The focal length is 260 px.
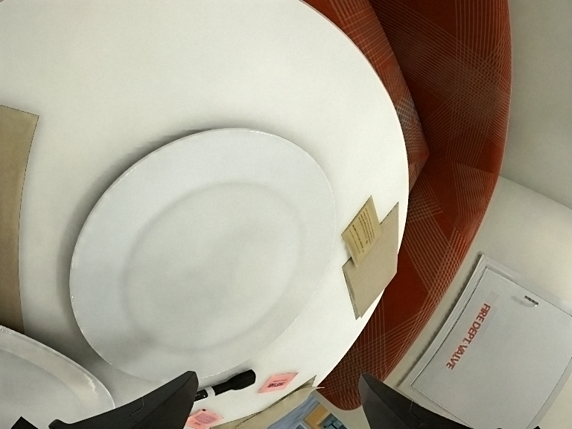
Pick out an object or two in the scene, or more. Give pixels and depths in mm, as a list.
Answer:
- pink packet (285, 380): 295 mm
- tan packet (359, 228): 242 mm
- white plate (153, 304): 129 mm
- brown paper (366, 285): 328 mm

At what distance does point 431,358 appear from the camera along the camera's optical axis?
901 millimetres

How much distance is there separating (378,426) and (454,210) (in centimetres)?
101.7

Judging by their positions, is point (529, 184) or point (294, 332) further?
point (529, 184)

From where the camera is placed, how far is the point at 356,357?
0.90 m

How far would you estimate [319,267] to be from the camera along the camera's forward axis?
21.0 cm

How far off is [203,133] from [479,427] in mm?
1384

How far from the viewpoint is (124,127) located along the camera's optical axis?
0.296 feet

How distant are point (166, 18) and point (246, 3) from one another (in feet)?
0.14

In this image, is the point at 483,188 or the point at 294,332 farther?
the point at 483,188

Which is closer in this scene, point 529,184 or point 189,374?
point 189,374

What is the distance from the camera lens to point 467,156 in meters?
0.83

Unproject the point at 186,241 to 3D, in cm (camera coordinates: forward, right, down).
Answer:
(13.0, -5.3, 1.4)

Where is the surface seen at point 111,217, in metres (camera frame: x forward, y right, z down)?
(0.092, -0.074, 0.001)

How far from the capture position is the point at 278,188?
6.09 inches

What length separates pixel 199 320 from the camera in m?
0.16

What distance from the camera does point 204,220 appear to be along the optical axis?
5.20 inches

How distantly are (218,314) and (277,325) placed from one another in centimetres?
6.3
